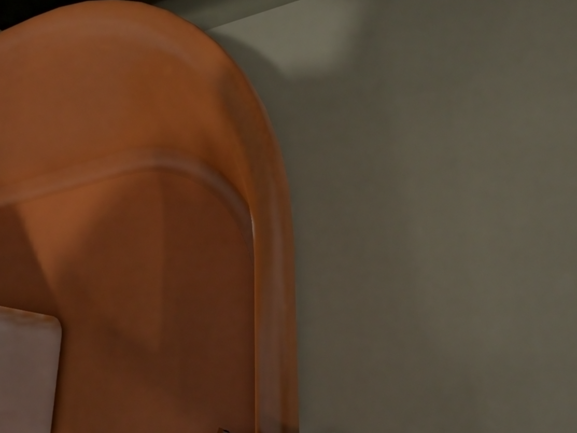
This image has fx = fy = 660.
The scene depth at the surface at (413, 309) is 119 mm.
The scene depth at the surface at (212, 254) is 134 mm.
The scene depth at the surface at (17, 246) is 165 mm.
The scene depth at the surface at (241, 78) is 102 mm.
The scene depth at the surface at (502, 328) is 110 mm.
The scene depth at the surface at (257, 381) is 88 mm.
The depth of the surface at (491, 339) is 111 mm.
The 3D distance between the surface at (491, 339) and the surface at (257, 381) comes to 45 mm.
